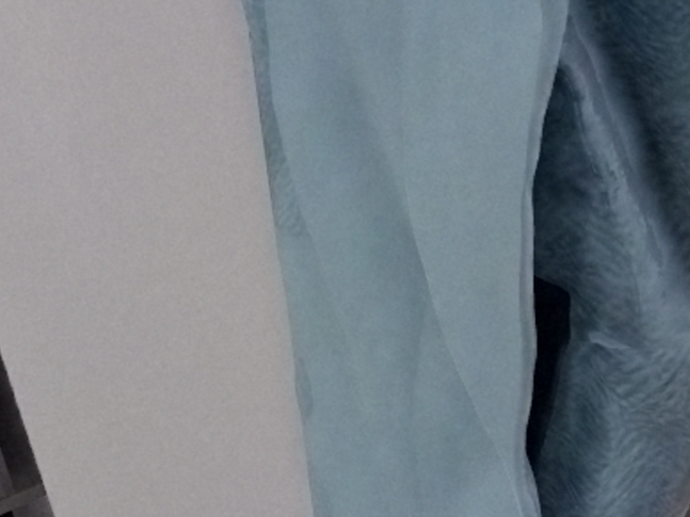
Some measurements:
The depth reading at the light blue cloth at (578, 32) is 16.5cm.
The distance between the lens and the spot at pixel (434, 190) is 18.5cm.
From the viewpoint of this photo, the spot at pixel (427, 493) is 22.6cm away.
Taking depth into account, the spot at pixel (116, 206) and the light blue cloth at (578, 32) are 19.3cm apart.
